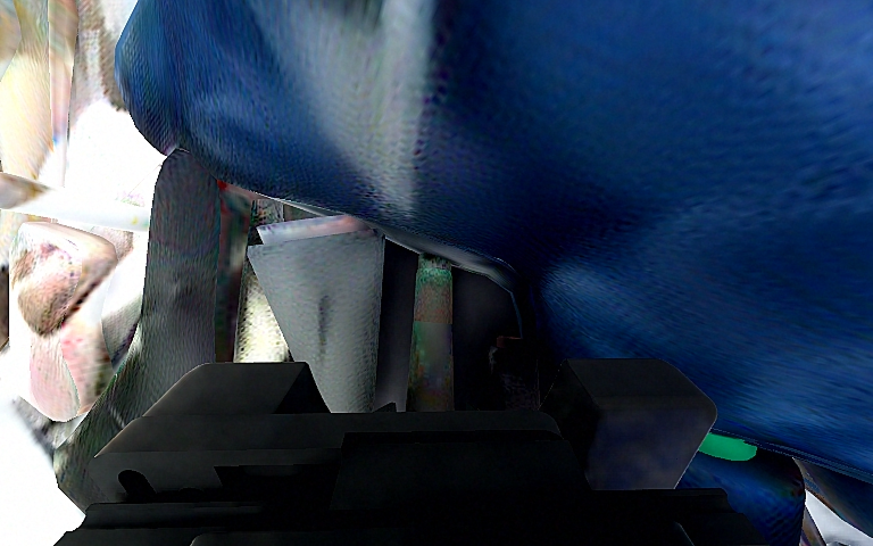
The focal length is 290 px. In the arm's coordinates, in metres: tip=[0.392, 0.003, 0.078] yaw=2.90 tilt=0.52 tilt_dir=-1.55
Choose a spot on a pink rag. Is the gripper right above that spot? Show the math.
Pink rag: pixel (71, 377)
Going straight down, the gripper lands at: (433, 402)
Offset right in the image ~ -0.212 m
Offset up in the image ~ 0.013 m
Image right, in the arm's axes = (cos(yaw), sin(yaw)) = (cos(2.90), sin(2.90)) = (-0.971, 0.239)
Image up, in the arm's axes = (-sin(yaw), cos(yaw)) = (-0.239, -0.971)
Move = offset right * image right + offset up * image up = -0.212 * (-0.971, 0.239) + 0.013 * (-0.239, -0.971) = (0.203, -0.063) m
Goal = tip + move = (0.392, 0.003) + (0.203, -0.063) = (0.595, -0.060) m
Length of the move = sqrt(0.203**2 + (-0.063)**2) = 0.213 m
Lined up (within 0.02 m)? 0.213 >= 0.02, so no
